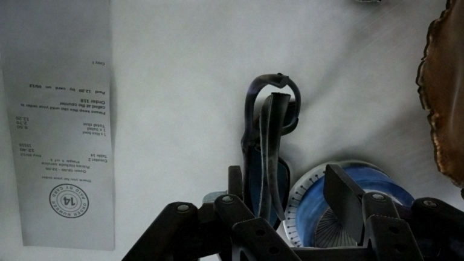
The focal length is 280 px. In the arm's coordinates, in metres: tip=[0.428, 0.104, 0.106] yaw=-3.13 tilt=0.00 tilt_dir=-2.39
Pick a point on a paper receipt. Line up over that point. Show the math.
Paper receipt: pixel (75, 110)
Spot straight below the gripper: (276, 167)
Error right in the picture ≈ -0.149 m
Error up in the picture ≈ 0.030 m
Picture right, in the arm's axes = (cos(yaw), sin(yaw)) = (cos(-3.13), sin(-3.13)) = (-1.000, -0.012)
Picture up, in the arm's axes = (-sin(yaw), cos(yaw)) = (0.012, -1.000)
Move = error right × picture right + error up × picture up = -0.149 × (-1.000, -0.012) + 0.030 × (0.012, -1.000) = (0.149, -0.028) m
New position = tip + move = (0.428, 0.104) + (0.149, -0.028) = (0.577, 0.076) m
Distance to move = √(0.149² + (-0.028)²) = 0.152 m
Lined up to begin with (within 0.02 m)? 0.152 ≥ 0.02, so no
